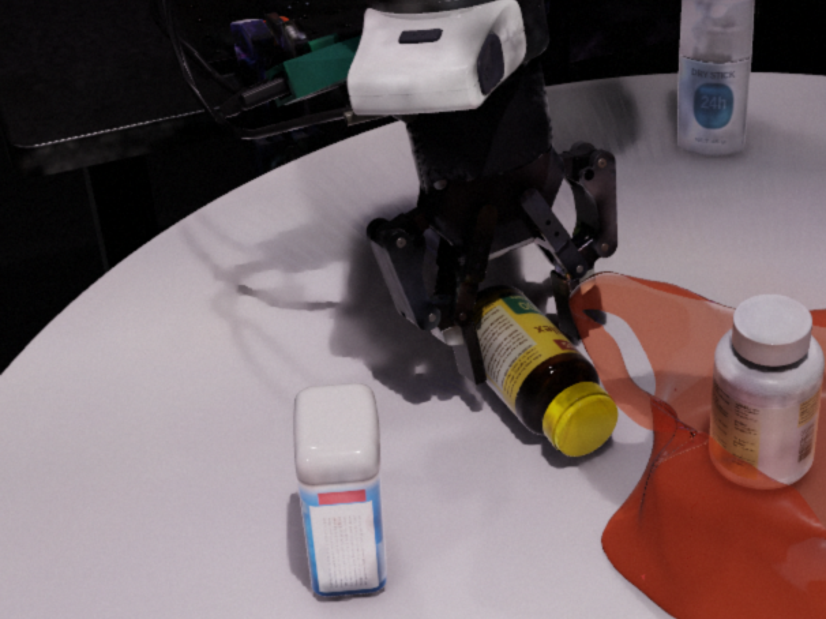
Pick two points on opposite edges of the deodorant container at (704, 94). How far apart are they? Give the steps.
Real size ~ 4.7 cm
Opposite edges: (677, 102), (748, 107)
Size in pixels = sqrt((748 - 677)**2 + (107 - 102)**2) = 71 px
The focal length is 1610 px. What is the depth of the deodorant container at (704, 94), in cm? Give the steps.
Distance from the camera = focal length * real size / size in pixels = 1610 * 4.7 / 71 = 106.6 cm
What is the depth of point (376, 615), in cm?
79.9
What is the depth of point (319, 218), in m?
1.049
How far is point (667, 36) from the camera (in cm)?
128.6
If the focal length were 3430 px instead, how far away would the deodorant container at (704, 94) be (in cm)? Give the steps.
Distance from the camera = focal length * real size / size in pixels = 3430 * 4.7 / 71 = 227.1 cm
